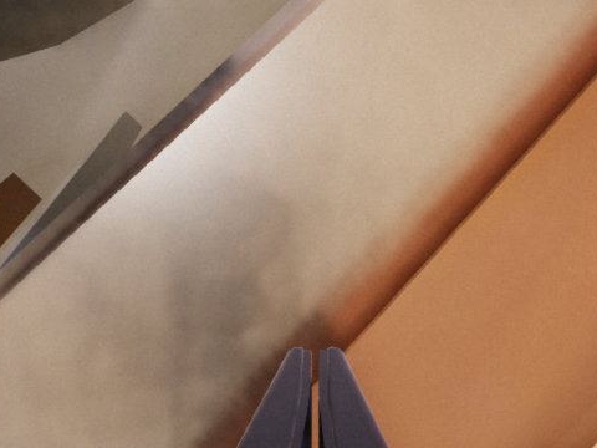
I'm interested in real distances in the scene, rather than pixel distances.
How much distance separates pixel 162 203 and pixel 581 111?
70 mm

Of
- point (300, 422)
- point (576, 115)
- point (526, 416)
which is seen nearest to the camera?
point (300, 422)

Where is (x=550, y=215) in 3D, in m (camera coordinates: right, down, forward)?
(0.042, -0.001, 0.126)

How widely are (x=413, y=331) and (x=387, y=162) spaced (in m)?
0.03

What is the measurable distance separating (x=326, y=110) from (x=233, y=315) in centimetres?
3.9

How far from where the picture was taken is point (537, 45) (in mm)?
126

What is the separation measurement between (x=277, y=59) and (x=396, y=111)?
22mm

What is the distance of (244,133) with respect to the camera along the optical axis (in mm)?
125

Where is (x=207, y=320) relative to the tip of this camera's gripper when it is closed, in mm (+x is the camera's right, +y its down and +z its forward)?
(-18, -5, 33)

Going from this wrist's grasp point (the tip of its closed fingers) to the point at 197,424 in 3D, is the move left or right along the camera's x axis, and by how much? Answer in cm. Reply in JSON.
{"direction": "left", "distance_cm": 2.1}

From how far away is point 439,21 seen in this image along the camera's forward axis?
0.12 m

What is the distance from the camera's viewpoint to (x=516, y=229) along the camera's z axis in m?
0.13

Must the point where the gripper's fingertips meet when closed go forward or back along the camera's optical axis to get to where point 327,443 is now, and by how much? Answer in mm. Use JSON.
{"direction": "back", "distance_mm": 25}

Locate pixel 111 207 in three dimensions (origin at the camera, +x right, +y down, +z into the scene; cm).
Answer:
(-3.1, -0.3, 12.6)

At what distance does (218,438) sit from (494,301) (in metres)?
0.06

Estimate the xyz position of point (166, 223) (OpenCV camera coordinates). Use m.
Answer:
(-0.022, 0.000, 0.128)

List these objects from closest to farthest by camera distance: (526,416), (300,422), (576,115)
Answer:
(300,422) → (576,115) → (526,416)

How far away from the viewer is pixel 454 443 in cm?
14.0

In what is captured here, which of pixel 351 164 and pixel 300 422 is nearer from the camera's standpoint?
pixel 300 422

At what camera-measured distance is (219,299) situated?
13.3 cm

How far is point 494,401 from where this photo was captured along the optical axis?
0.14m

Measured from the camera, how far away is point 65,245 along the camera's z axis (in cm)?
12.8

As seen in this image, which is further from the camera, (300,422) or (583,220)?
(583,220)

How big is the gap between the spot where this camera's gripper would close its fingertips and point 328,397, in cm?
1.6

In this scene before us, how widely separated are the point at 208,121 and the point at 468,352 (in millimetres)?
60

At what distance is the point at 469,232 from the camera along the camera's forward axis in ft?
0.41
